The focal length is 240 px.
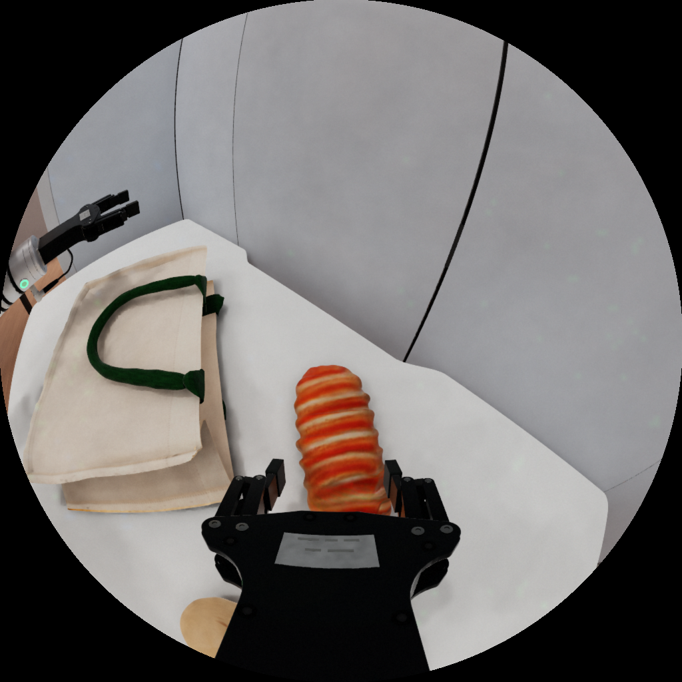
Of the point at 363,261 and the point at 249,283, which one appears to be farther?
the point at 249,283

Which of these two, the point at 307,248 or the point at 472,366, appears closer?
the point at 472,366

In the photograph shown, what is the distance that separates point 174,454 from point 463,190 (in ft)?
0.950

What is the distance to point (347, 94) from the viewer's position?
0.148 meters

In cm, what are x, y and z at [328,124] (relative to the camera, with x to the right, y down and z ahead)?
(-1.4, -24.0, 18.4)

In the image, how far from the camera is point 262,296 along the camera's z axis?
1.064 feet

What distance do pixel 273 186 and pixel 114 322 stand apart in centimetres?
28.9

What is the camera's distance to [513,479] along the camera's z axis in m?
0.171

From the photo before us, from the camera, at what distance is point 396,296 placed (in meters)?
0.261

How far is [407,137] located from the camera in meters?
0.151

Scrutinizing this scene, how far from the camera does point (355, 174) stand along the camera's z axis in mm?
206

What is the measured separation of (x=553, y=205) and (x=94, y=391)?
42.6 centimetres

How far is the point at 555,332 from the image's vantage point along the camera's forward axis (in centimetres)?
15.2

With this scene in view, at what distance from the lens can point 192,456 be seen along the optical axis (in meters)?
0.107

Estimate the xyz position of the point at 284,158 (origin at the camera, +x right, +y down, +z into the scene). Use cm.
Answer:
(-7.8, -24.8, 24.8)

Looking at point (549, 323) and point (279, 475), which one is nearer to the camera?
point (279, 475)

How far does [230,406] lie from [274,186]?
0.305m
